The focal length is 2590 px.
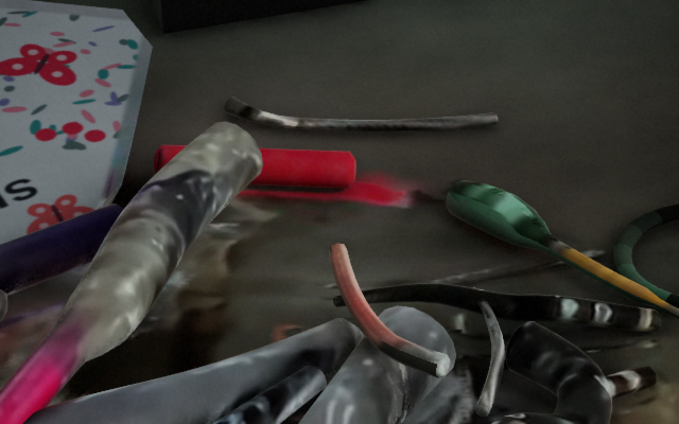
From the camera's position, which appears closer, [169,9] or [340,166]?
[340,166]

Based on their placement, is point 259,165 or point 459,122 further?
point 459,122

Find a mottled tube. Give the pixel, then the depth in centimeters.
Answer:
(215,178), 129.6 centimeters

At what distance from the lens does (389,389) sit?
3.913 feet

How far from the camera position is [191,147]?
1308 millimetres

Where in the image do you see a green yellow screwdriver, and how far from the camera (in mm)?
(463, 199), 1350 mm

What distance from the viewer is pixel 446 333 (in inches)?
48.30

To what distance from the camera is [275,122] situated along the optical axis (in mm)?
1452

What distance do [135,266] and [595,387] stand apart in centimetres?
22.5

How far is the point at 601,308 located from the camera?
4.123 feet

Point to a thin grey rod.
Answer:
(438, 123)

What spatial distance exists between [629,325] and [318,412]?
0.179 metres

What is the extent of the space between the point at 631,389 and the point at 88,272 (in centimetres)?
26.3

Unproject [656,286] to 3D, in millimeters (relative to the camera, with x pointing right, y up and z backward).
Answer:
(159, -38, -1297)

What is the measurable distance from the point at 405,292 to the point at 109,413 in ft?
0.583

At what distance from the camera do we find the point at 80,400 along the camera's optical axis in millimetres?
1176

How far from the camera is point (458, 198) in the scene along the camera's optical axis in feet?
4.436

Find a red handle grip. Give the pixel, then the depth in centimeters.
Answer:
(299,165), 139.1 centimeters

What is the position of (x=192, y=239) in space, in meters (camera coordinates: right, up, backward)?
(-0.073, -0.013, -1.280)

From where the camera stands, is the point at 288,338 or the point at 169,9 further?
the point at 169,9

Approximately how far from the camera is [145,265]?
1232mm
